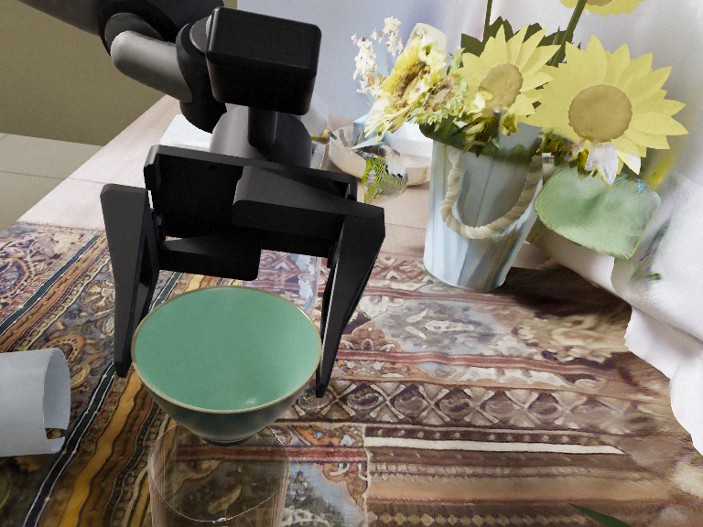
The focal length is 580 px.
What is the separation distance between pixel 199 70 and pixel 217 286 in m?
0.12

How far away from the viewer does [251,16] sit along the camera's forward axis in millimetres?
217

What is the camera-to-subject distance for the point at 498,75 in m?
0.50

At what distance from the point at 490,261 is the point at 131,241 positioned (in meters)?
0.47

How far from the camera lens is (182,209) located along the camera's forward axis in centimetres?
30.4

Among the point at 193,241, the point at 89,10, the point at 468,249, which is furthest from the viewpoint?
the point at 468,249

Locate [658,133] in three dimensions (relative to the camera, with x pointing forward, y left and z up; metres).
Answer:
(0.472, -0.250, 0.106)

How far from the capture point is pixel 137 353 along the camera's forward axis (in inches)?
9.74

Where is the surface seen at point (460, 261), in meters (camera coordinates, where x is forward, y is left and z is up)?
(0.650, -0.122, 0.003)

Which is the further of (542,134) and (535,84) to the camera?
(542,134)

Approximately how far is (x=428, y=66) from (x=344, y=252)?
38.2 centimetres

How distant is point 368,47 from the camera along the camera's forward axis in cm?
60.6

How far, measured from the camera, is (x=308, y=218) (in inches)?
10.74

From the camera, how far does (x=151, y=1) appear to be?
33.6 centimetres

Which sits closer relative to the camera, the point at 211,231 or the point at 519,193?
the point at 211,231

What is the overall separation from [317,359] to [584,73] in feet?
1.23

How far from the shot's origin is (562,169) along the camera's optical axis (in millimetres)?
524

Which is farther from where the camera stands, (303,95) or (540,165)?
(540,165)

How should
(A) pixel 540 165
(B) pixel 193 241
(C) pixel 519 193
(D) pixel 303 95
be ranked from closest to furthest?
(D) pixel 303 95
(B) pixel 193 241
(A) pixel 540 165
(C) pixel 519 193

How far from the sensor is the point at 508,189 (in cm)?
58.5

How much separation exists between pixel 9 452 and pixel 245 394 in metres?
0.19

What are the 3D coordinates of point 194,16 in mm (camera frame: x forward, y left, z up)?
(354, 96, 151)

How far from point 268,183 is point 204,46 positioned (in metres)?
0.11
